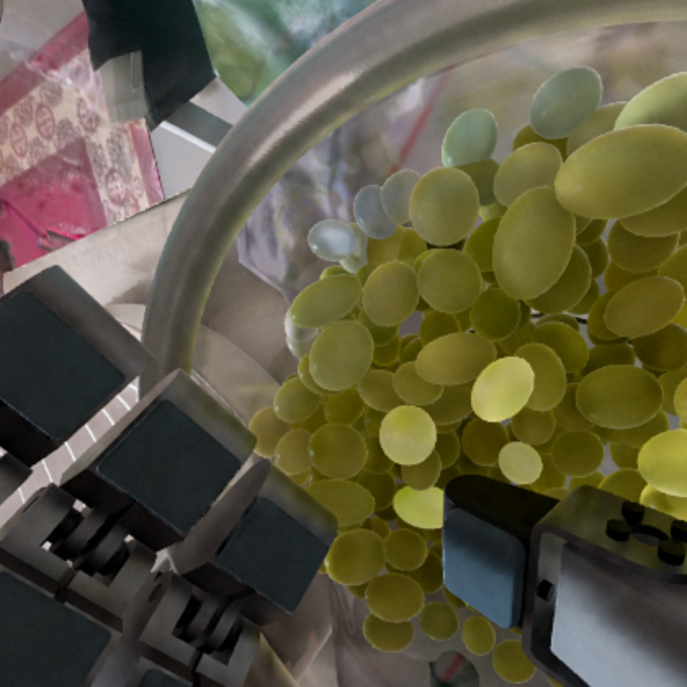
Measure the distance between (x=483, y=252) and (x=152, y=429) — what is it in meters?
0.095

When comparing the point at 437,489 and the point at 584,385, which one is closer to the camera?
the point at 584,385

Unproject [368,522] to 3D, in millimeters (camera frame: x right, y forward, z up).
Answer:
(12, 193, -81)

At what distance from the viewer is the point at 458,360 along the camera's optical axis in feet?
0.395

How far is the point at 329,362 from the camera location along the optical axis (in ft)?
0.446

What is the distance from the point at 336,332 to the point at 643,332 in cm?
8.5

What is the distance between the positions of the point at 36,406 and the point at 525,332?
134 millimetres

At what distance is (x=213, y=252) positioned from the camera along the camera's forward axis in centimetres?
13.5

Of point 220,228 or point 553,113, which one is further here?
point 220,228

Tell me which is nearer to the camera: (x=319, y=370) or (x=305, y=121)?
(x=305, y=121)

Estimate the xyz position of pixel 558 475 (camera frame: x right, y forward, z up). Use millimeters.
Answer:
(78, 153, -48)

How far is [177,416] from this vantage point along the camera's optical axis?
0.089 meters

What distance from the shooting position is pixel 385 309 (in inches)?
5.03

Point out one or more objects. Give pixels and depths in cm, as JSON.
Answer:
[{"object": "green grape", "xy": [413, 429], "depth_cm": 13.3}, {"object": "loose grape", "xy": [545, 236], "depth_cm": 9.9}]

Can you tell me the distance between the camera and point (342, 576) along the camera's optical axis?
0.161 metres

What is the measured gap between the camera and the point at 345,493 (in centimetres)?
16.1

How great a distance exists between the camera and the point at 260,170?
0.117 metres

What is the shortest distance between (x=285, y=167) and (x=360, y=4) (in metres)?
0.278
